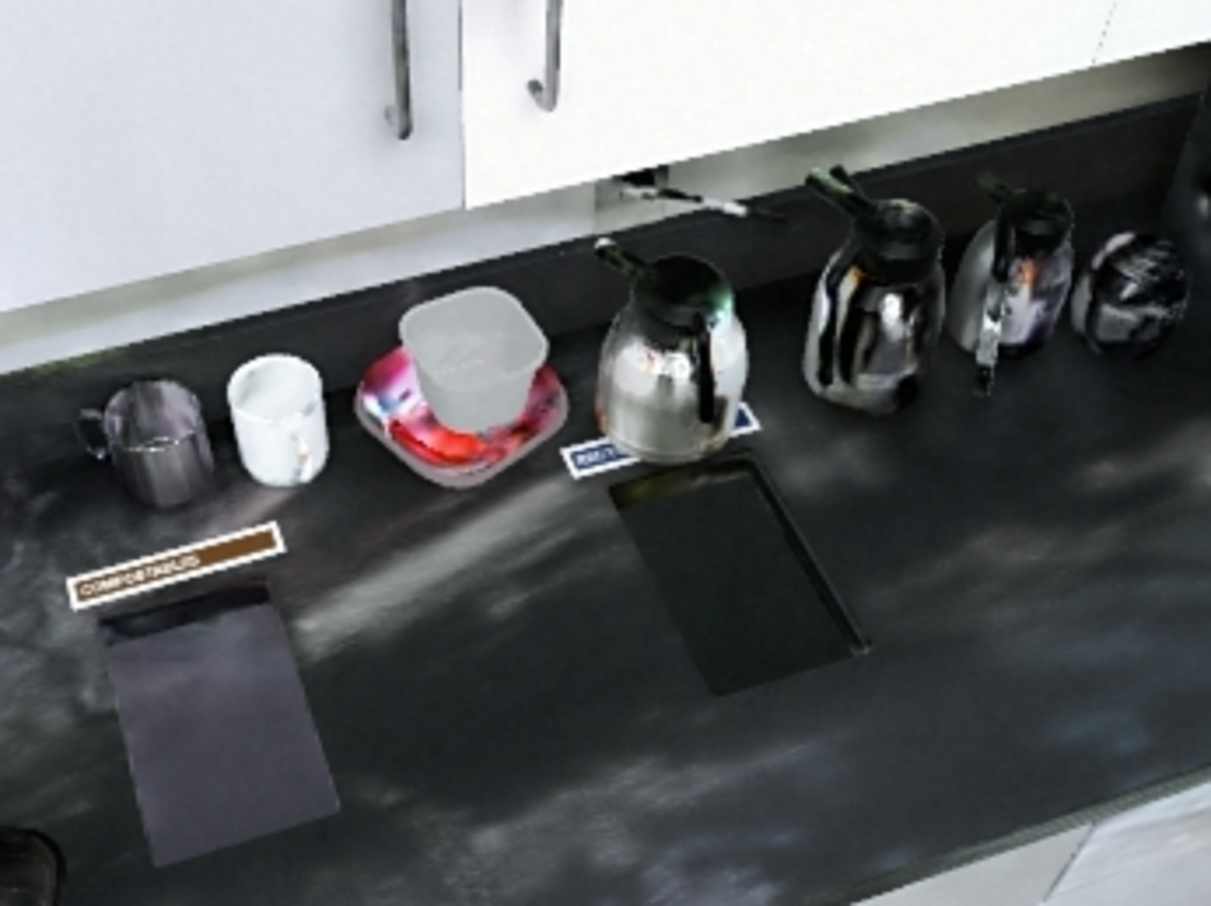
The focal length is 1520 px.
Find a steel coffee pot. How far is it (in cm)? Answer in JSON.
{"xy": [1027, 281], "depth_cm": 136.1}
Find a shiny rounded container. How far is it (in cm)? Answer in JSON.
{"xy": [1153, 288], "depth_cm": 136.9}
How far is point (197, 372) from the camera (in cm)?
133.5
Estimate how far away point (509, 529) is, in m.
1.311
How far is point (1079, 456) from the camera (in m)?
1.363
